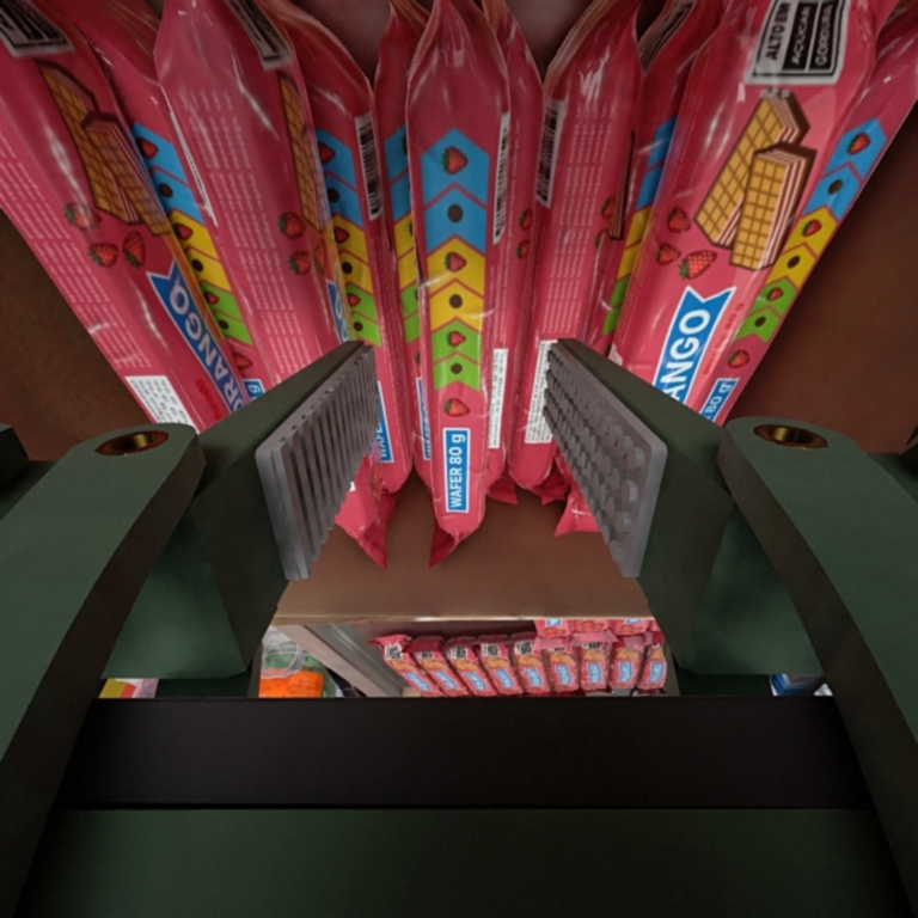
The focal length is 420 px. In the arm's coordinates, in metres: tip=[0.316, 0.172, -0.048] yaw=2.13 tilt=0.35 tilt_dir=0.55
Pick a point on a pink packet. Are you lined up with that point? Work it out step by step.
Pink packet: pixel (219, 90)
Going straight down, the gripper lands at: (461, 323)
Offset right in the image ≈ -0.056 m
Offset up in the image ≈ 0.060 m
Image right, in the arm's axes = (cos(yaw), sin(yaw)) = (cos(2.13), sin(2.13)) = (-0.531, 0.848)
Image up, in the arm's axes = (-sin(yaw), cos(yaw)) = (-0.848, -0.531)
Move = offset right * image right + offset up * image up = -0.056 * (-0.531, 0.848) + 0.060 * (-0.848, -0.531) = (-0.021, -0.079) m
New position = tip + move = (0.316, 0.172) + (-0.021, -0.079) = (0.295, 0.093) m
Distance to move = sqrt((-0.021)^2 + (-0.079)^2) = 0.082 m
Lined up (within 0.02 m)? 0.082 >= 0.02, so no
